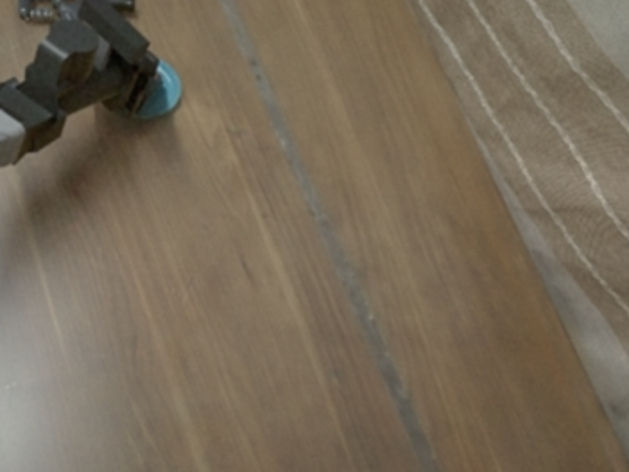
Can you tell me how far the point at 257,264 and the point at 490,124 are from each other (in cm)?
38.8

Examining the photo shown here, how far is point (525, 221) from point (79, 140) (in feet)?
2.004

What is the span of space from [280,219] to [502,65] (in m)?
0.360

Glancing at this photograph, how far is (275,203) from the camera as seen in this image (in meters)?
1.510

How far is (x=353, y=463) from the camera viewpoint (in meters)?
1.370

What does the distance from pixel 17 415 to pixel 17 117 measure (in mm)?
341

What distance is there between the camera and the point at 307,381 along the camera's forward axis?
1.407 metres

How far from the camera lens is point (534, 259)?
156.0 cm

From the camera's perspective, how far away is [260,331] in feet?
4.677

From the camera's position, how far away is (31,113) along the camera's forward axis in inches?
51.64

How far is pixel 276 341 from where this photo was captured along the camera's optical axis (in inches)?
56.02

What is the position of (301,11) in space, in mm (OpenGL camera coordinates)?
(-18, 329, -1660)

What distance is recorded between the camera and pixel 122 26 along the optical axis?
1360 mm

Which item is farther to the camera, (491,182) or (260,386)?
(491,182)

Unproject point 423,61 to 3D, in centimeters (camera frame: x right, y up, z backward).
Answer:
(16.2, 25.8, -166.0)

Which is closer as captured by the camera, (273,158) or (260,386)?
(260,386)

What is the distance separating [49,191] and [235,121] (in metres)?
0.267

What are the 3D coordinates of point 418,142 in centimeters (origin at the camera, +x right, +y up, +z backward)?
(14.8, 13.3, -159.5)

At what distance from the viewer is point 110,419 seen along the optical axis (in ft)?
4.408

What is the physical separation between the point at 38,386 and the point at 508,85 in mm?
708
